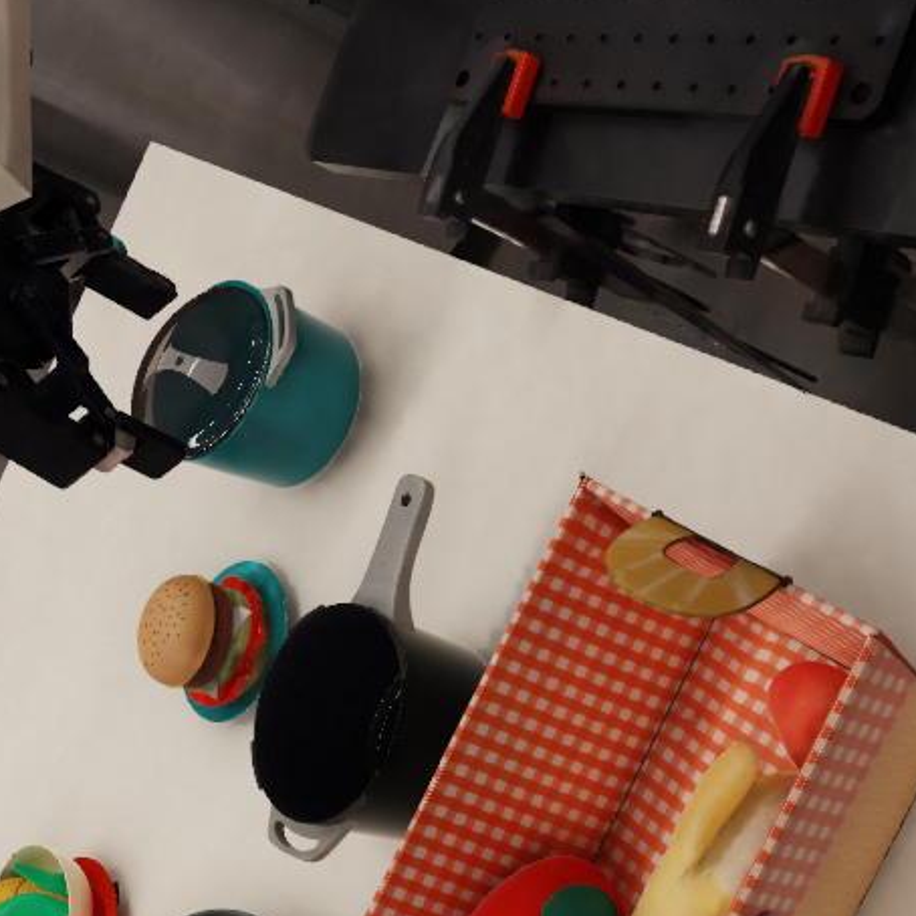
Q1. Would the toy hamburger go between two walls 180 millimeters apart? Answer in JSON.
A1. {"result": true}

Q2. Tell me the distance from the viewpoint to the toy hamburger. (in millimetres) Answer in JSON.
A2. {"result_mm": 1124}

